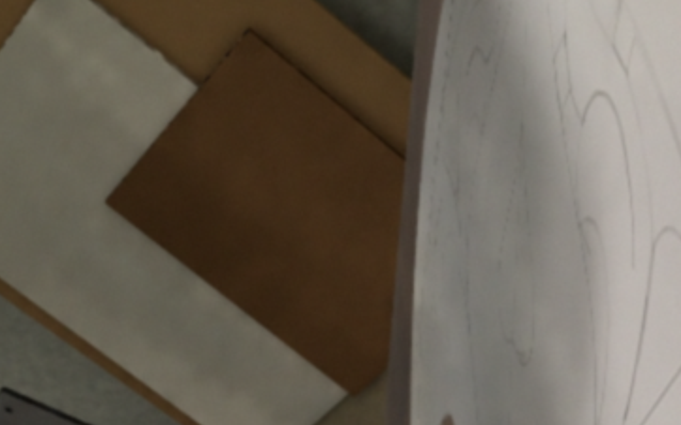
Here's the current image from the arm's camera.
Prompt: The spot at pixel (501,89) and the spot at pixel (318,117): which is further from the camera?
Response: spot at pixel (318,117)

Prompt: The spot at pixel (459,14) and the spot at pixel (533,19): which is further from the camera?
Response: spot at pixel (459,14)

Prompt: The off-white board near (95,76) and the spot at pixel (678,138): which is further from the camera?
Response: off-white board near (95,76)

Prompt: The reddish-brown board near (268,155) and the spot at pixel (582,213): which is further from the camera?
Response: reddish-brown board near (268,155)

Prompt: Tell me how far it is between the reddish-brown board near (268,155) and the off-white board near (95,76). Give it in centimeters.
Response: 33.4

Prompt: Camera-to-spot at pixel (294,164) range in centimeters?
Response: 206.3

